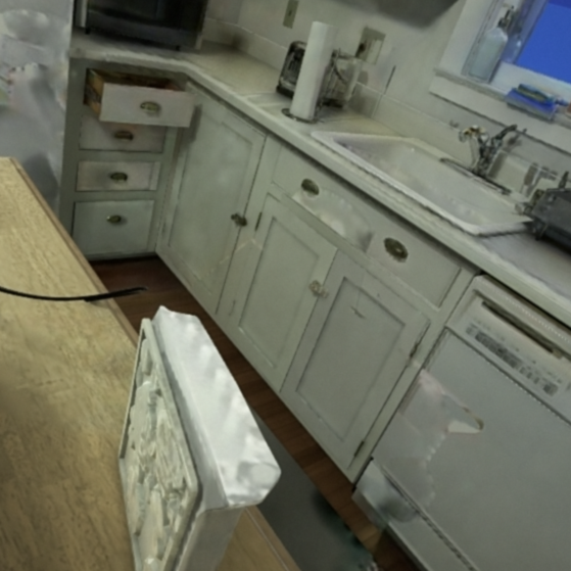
hey which is further back, the kitchen drawer near (106,231) or the white rectangular block near (145,485)

The kitchen drawer.

For this image, is the camera closer to point (58,193) or not, when compared with point (477,277)?

No.

Give me the range from the camera to point (187,201). Answer in metres.

2.13 m.

How far does point (558,340) lie from the point of view of this shot, in metres?

1.06 m.

hey which is further back, point (562,306) or point (419,201)

Point (419,201).

